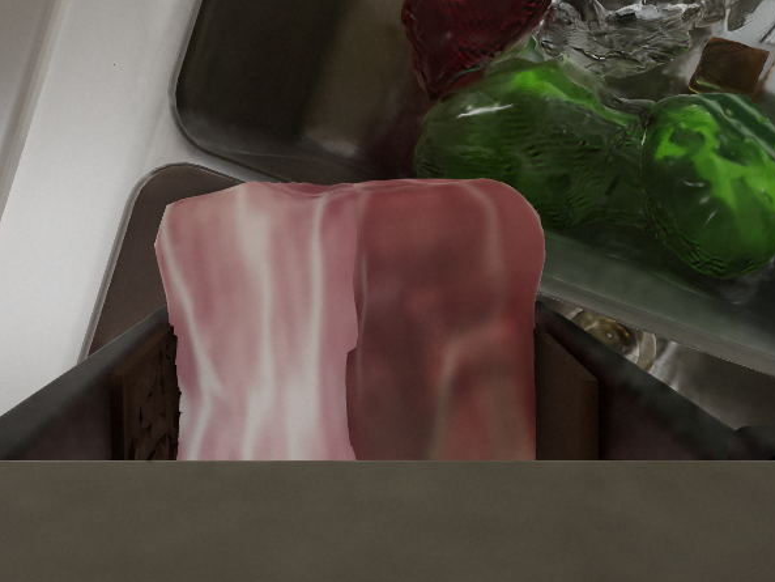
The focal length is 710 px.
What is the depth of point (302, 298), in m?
0.128
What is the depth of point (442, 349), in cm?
12.9
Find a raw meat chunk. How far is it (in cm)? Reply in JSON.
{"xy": [442, 353], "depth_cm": 12.9}
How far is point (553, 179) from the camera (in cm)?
47.2
